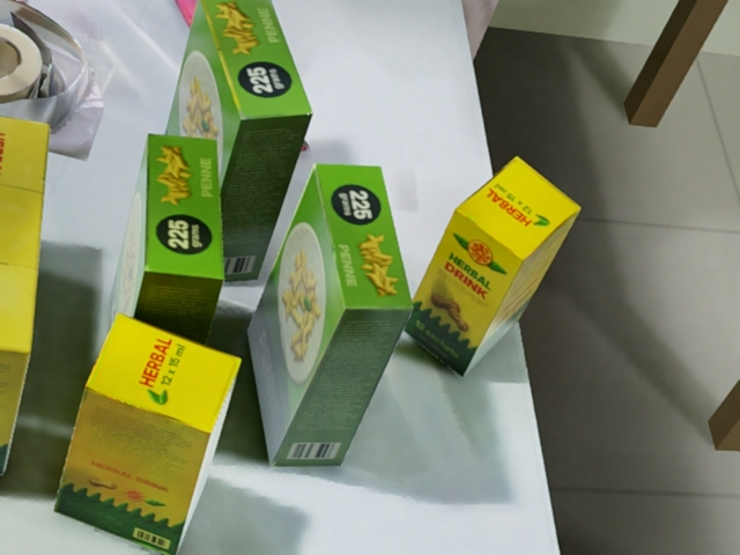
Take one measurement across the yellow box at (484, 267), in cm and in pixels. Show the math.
Real size ≈ 12.6 cm
Edge pixels: (435, 356), (537, 173)
Size in pixels = √((537 − 435)² + (356 − 173)²) = 210 px
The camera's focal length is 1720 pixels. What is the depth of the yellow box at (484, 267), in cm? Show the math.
Distance = focal length × real size / size in pixels = 1720 × 12.6 / 210 = 103.2 cm
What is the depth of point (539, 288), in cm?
207.8
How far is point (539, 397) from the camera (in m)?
1.975
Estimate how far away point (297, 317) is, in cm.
90.6
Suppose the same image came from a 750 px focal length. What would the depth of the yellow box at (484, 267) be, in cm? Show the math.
Distance = focal length × real size / size in pixels = 750 × 12.6 / 210 = 45.0 cm
